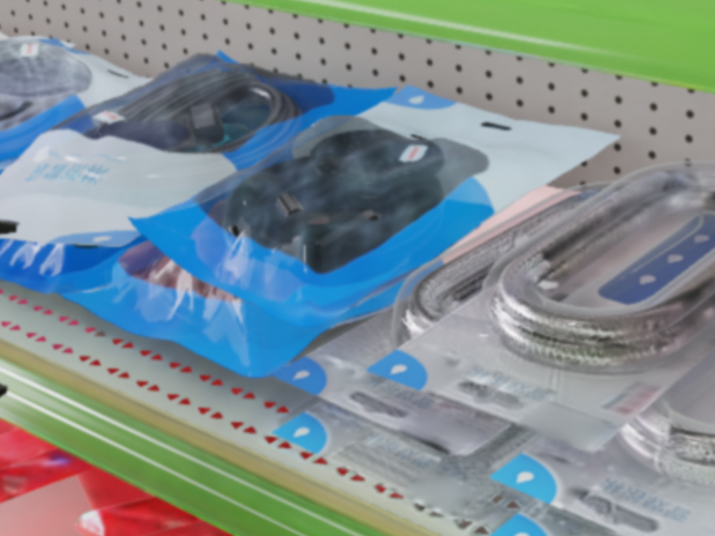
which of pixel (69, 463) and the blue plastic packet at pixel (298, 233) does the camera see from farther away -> pixel (69, 463)
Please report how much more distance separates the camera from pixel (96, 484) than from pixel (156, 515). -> 16.9 centimeters
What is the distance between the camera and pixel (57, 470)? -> 115.2 centimeters
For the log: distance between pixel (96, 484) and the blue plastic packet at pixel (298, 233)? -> 47.8 centimeters
